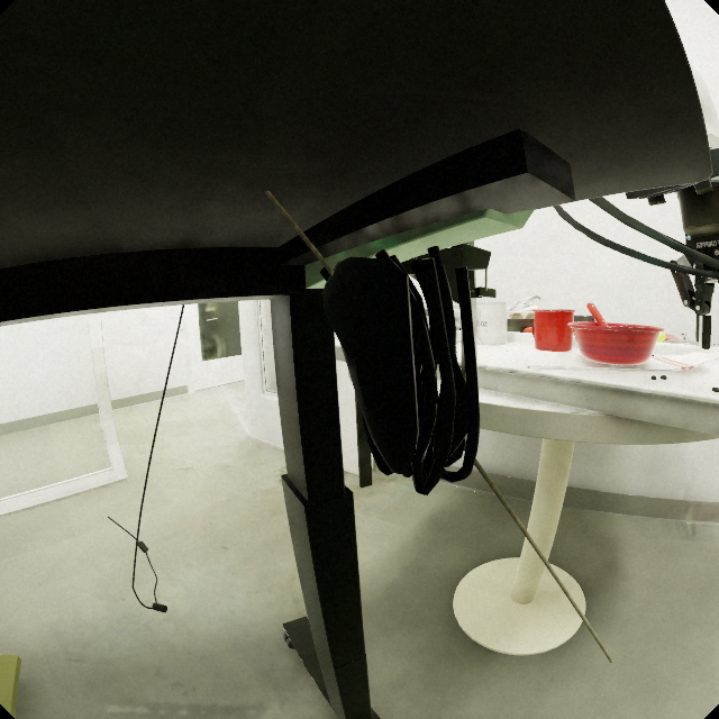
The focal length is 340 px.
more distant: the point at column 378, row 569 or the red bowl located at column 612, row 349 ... The point at column 378, row 569.
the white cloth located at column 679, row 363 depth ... 36.0cm.
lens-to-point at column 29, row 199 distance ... 8.9cm.
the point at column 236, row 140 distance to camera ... 10.0cm.
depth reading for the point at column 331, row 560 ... 31.1cm.
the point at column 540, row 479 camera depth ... 66.6cm.
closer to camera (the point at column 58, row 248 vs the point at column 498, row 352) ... The point at column 58, row 248.
